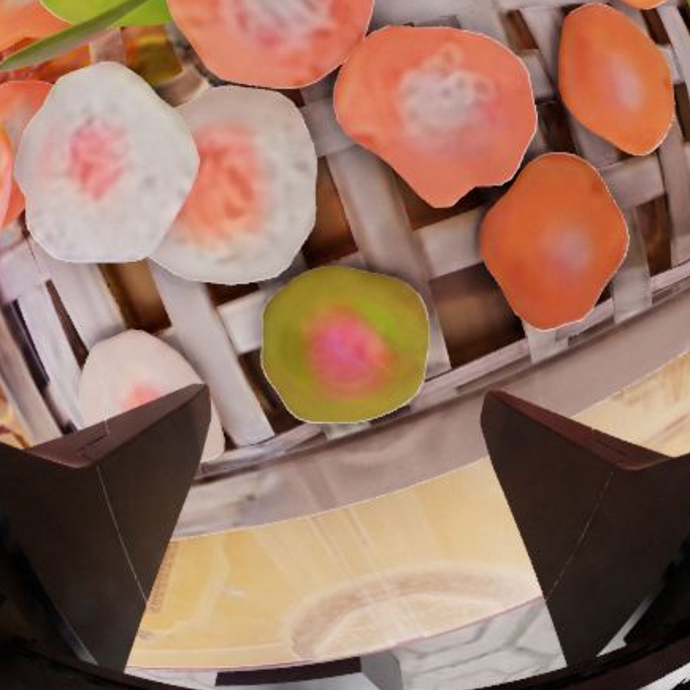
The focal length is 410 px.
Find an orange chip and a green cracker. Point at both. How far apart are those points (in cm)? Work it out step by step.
Orange chip: at (567, 245), depth ≈ 13.0 cm
Green cracker: at (343, 318), depth ≈ 14.0 cm
Difference across the image ≈ 8.5 cm
Depth difference = 14.0 − 13.0 = 1.0 cm
Total distance = √(difference across the image² + depth difference²) = √(8.5² + 1.0²) = 8.6 cm
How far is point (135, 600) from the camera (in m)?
0.061
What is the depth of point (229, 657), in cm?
23.7
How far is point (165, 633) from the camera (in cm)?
23.0
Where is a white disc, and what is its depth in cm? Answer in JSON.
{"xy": [262, 186], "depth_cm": 12.7}
